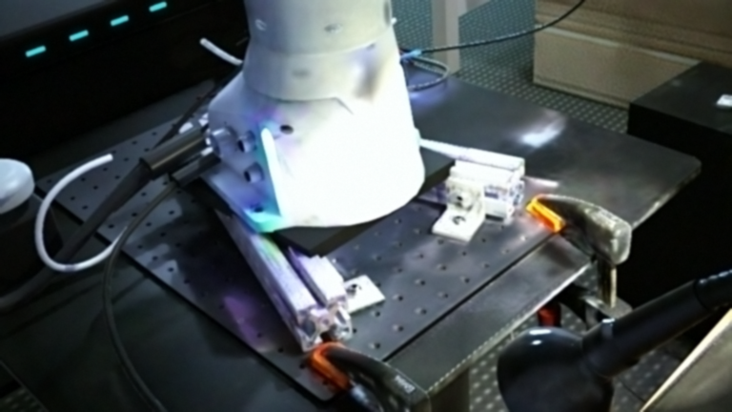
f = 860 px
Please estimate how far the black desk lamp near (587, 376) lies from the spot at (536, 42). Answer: around 2434 mm
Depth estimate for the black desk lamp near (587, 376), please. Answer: around 217 mm
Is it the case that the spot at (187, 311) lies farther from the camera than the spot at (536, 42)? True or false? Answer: false
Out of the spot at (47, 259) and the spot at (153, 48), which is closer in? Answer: the spot at (47, 259)
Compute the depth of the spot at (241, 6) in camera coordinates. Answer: around 1071 mm
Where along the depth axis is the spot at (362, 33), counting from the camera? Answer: around 624 mm
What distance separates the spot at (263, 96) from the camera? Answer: around 663 mm
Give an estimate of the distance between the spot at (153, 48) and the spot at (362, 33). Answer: around 456 mm
